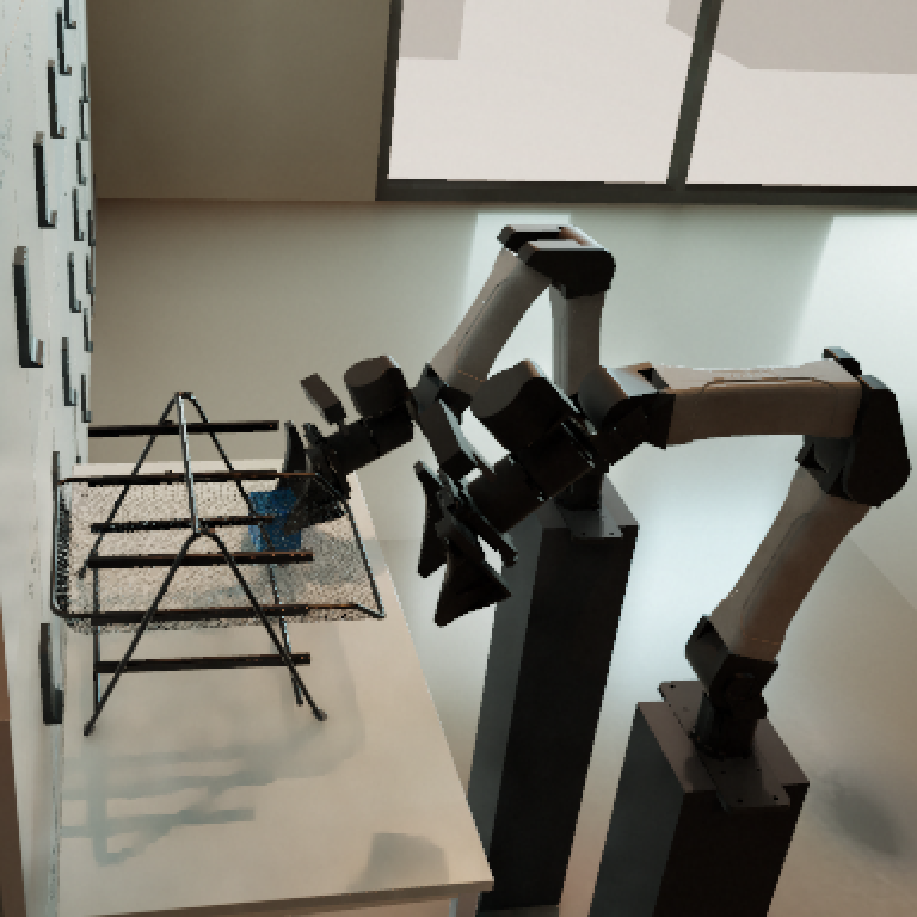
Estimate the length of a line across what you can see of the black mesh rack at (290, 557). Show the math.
Actual span ≈ 35.3 cm
Edges: (50, 568), (365, 549)
Span in the image = √((365 - 50)² + (568 - 549)²) = 316 px
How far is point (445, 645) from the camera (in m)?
2.726
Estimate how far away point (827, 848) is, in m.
2.286
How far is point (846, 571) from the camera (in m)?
3.086
